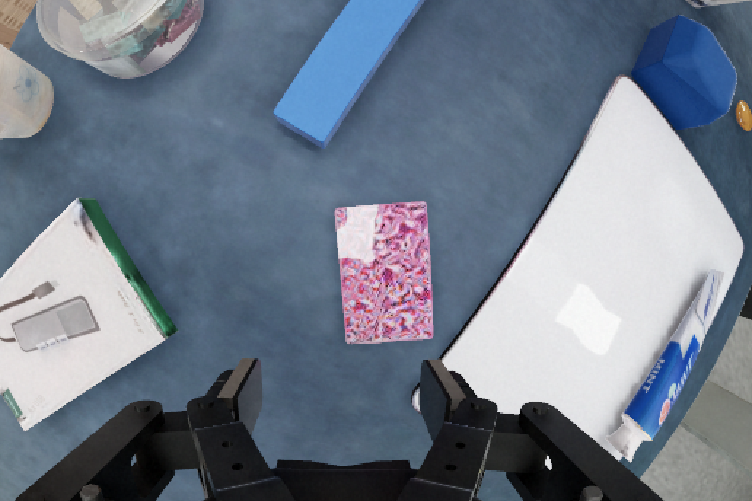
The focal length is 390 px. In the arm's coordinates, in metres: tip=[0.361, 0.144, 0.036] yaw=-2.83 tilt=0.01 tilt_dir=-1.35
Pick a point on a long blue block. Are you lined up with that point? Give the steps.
Long blue block: at (306, 112)
Spot straight below the gripper: (339, 318)
Offset right in the picture ≈ -0.020 m
Offset up in the picture ≈ 0.122 m
Picture right, in the arm's axes = (cos(yaw), sin(yaw)) = (cos(-2.83), sin(-2.83)) = (-0.952, -0.307)
Picture up, in the arm's axes = (-sin(yaw), cos(yaw)) = (0.307, -0.952)
Move = offset right · picture right + offset up · picture up = -0.020 · (-0.952, -0.307) + 0.122 · (0.307, -0.952) = (0.056, -0.110) m
Goal = tip + move = (0.361, 0.144) + (0.056, -0.110) = (0.417, 0.034) m
Distance to move = √(0.056² + (-0.110)²) = 0.123 m
Lined up (within 0.02 m)? 0.123 ≥ 0.02, so no
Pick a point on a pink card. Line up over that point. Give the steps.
Pink card: at (401, 308)
Spot straight below the gripper: (339, 318)
Offset right in the picture ≈ 0.038 m
Offset up in the picture ≈ 0.008 m
Picture right, in the arm's axes = (cos(yaw), sin(yaw)) = (cos(-2.83), sin(-2.83)) = (-0.952, -0.307)
Picture up, in the arm's axes = (-sin(yaw), cos(yaw)) = (0.307, -0.952)
Move = offset right · picture right + offset up · picture up = 0.038 · (-0.952, -0.307) + 0.008 · (0.307, -0.952) = (-0.034, -0.019) m
Goal = tip + move = (0.361, 0.144) + (-0.034, -0.019) = (0.327, 0.125) m
Distance to move = √((-0.034)² + (-0.019)²) = 0.039 m
Lined up before the move (within 0.02 m)? 0.039 ≥ 0.02, so no
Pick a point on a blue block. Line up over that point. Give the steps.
Blue block: at (672, 58)
Spot straight below the gripper: (339, 318)
Offset right in the picture ≈ 0.229 m
Offset up in the picture ≈ 0.187 m
Picture right, in the arm's axes = (cos(yaw), sin(yaw)) = (cos(-2.83), sin(-2.83)) = (-0.952, -0.307)
Picture up, in the arm's axes = (-sin(yaw), cos(yaw)) = (0.307, -0.952)
Move = offset right · picture right + offset up · picture up = 0.229 · (-0.952, -0.307) + 0.187 · (0.307, -0.952) = (-0.161, -0.248) m
Goal = tip + move = (0.361, 0.144) + (-0.161, -0.248) = (0.200, -0.104) m
Distance to move = √((-0.161)² + (-0.248)²) = 0.296 m
Lined up before the move (within 0.02 m)? 0.296 ≥ 0.02, so no
